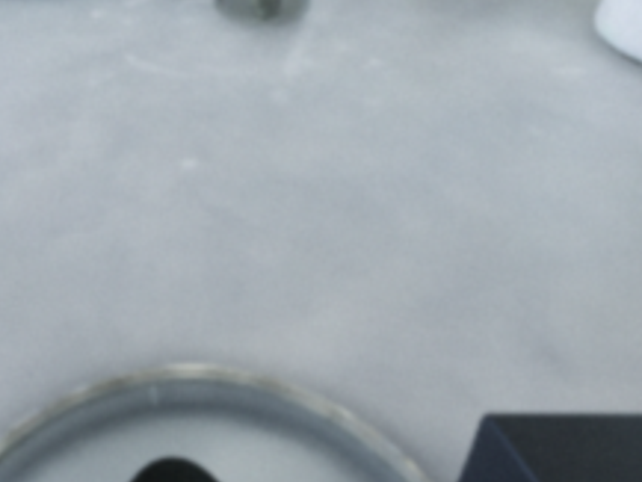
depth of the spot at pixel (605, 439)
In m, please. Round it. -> About 0.05 metres.
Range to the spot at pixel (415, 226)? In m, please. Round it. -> About 0.30 metres.
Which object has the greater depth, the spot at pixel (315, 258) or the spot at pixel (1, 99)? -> The spot at pixel (1, 99).
